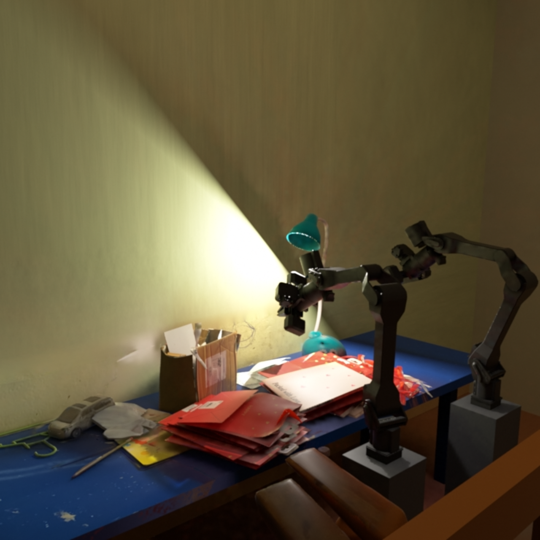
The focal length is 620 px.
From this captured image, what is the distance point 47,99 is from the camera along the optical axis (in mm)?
1505

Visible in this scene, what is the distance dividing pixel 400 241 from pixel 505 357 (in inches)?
33.81

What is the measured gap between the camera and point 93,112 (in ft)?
5.200

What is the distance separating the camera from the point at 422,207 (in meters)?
2.582

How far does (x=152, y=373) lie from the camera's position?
71.93 inches

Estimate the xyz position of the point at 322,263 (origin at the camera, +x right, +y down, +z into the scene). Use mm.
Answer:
(141, -18, 1689)

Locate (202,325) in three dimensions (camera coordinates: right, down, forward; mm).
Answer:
(-208, 170, 1921)

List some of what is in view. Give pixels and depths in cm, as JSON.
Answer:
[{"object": "teal desk lamp", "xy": [301, 239], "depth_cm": 198.6}, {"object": "red heart envelope", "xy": [237, 409], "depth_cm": 151.9}, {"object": "grey toy car", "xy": [68, 420], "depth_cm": 155.2}, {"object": "grey cloth", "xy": [132, 425], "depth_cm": 158.3}]

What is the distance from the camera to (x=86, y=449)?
1.495m

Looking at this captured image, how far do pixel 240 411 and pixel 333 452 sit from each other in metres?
1.053

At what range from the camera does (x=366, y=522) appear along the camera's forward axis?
3.809 ft

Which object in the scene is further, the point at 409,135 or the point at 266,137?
the point at 409,135

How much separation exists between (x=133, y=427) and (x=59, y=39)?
971 millimetres

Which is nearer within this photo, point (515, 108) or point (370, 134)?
point (370, 134)

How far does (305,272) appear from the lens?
170.0 centimetres

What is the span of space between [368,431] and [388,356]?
3.763ft

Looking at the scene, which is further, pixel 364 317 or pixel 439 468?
pixel 364 317

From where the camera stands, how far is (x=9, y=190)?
148.0 cm
